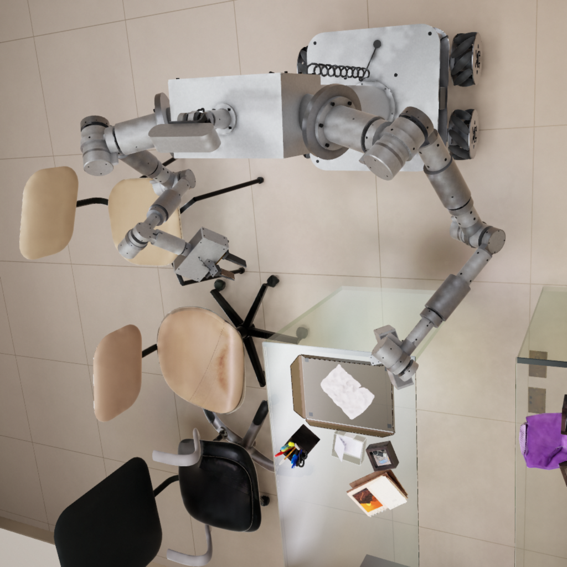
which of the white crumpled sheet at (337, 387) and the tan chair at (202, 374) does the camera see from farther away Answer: tan chair
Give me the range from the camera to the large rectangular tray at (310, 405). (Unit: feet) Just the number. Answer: 7.2
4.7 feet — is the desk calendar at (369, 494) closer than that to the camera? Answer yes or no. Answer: no
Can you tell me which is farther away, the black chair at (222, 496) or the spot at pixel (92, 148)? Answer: black chair at (222, 496)
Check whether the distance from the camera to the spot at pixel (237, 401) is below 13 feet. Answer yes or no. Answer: yes
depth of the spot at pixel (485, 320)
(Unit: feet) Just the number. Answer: 8.5
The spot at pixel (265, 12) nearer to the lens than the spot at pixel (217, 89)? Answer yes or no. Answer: no
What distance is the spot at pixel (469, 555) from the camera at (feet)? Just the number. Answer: 9.6
